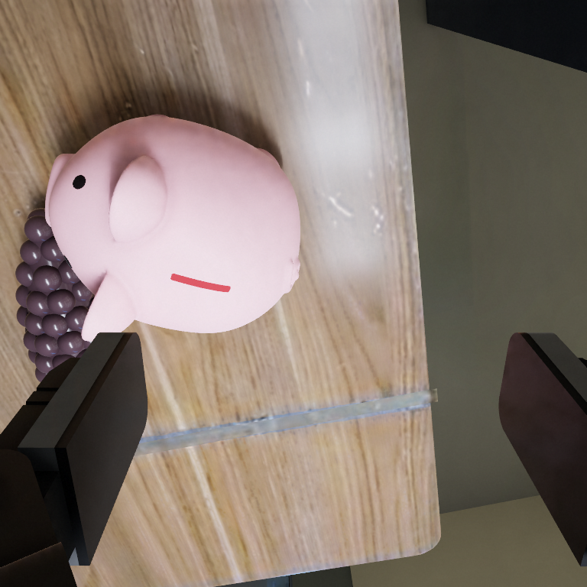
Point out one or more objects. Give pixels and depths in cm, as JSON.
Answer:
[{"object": "pink piggy bank", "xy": [121, 202], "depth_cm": 24.9}]

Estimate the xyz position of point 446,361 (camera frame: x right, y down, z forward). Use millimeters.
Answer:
(430, 190, 1567)

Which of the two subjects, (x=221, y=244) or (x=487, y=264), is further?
(x=487, y=264)

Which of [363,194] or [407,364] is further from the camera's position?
[407,364]

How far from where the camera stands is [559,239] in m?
1.393

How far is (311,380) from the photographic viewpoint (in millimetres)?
471

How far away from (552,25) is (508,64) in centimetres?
61.0

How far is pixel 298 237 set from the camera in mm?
326

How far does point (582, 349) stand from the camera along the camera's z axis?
1.569 m

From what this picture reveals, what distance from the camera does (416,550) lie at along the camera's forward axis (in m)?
0.592

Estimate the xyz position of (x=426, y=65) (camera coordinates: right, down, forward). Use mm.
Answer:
(279, -480, 1174)

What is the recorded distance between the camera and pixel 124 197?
0.249 meters

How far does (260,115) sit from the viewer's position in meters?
0.361

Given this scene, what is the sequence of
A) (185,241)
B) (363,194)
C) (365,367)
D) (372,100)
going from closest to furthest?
1. (185,241)
2. (372,100)
3. (363,194)
4. (365,367)

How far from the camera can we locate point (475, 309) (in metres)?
1.486

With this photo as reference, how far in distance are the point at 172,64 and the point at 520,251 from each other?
1.243m

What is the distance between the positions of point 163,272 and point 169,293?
0.51 inches

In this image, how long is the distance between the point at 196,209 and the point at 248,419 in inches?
10.27
